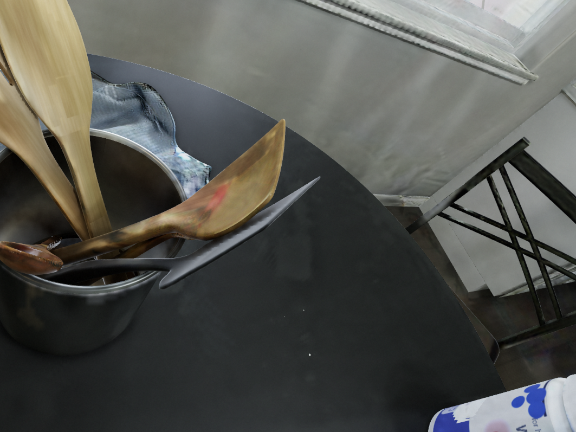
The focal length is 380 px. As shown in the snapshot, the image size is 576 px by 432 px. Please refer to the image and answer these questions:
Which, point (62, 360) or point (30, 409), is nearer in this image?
point (30, 409)

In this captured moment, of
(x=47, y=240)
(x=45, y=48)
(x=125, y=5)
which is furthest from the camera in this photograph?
(x=125, y=5)

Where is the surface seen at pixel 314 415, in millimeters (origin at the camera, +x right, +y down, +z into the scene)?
(28, 222, 437)

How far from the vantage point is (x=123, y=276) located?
1.208 ft

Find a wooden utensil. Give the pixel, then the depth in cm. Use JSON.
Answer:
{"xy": [2, 120], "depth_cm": 24.6}

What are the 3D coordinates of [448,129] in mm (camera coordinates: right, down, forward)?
(684, -369, 1668)

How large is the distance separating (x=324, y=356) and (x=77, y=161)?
0.36 m

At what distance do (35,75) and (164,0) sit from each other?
2.248ft

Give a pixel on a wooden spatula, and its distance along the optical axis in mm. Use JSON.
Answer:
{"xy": [33, 43], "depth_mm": 249}

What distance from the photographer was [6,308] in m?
0.29

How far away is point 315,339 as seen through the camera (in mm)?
495

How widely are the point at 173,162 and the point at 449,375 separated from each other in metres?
0.50

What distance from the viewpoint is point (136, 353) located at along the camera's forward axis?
380 mm

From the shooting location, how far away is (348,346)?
0.51 meters

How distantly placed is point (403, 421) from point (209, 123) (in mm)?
509

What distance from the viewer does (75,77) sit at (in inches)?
10.91

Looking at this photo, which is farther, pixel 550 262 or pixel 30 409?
pixel 550 262

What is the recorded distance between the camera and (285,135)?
2.336ft

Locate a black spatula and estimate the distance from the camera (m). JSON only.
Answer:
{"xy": [115, 265], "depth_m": 0.271}

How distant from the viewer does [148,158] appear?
1.061 feet
